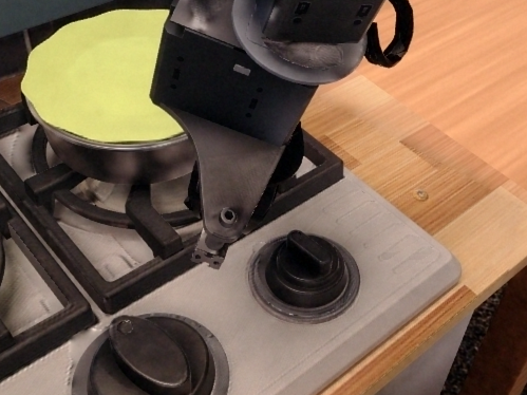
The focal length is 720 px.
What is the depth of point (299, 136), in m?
0.244
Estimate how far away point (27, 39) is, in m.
0.415
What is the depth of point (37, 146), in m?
0.345
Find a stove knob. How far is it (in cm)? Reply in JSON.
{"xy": [289, 271], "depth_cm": 30.3}
